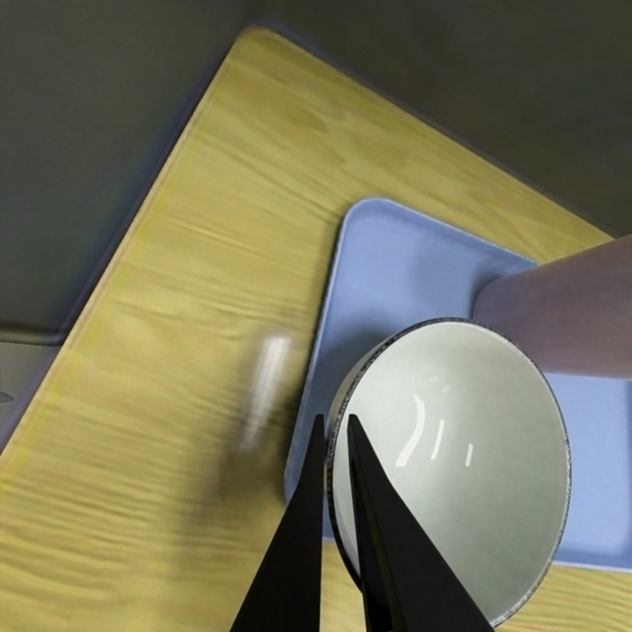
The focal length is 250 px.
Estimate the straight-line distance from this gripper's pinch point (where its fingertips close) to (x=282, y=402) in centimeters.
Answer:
5.7

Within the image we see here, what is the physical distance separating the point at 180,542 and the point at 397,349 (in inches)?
6.32

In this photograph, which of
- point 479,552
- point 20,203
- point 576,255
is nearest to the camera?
point 20,203

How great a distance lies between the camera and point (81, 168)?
0.110m

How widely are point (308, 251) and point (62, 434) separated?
176 millimetres

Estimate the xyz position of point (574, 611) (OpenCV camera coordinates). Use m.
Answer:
(0.196, 0.224, 0.189)

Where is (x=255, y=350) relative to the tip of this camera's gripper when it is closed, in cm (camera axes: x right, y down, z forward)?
(-4.8, -2.5, 4.9)

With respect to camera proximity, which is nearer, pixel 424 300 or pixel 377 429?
pixel 377 429

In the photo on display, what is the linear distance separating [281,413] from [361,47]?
10.79 inches

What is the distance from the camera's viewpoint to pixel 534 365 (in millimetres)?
126

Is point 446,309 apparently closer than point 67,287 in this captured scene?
No

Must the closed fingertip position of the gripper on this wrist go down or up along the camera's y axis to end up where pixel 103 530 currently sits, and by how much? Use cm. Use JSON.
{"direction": "down", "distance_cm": 6.4}

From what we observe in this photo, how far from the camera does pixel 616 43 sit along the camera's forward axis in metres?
0.141

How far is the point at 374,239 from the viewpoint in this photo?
0.630 feet

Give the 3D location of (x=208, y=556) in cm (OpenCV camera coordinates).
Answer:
(-6.0, 13.4, 13.9)

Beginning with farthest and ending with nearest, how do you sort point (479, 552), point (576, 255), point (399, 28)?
point (399, 28), point (576, 255), point (479, 552)

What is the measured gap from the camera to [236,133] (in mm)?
182

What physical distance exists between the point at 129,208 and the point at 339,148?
158 mm

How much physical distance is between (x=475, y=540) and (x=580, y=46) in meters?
0.287

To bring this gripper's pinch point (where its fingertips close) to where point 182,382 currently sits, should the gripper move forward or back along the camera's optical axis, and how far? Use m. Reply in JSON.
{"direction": "forward", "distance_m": 0.036}

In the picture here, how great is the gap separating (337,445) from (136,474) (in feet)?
0.366

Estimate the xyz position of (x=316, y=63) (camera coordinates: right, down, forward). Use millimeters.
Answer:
(1, -211, 209)

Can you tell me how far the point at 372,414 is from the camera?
0.155 m

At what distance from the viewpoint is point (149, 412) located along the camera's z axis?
0.143 m

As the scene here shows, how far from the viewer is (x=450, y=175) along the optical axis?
227 millimetres

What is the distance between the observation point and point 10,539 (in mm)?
121

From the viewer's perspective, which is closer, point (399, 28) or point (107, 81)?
point (107, 81)
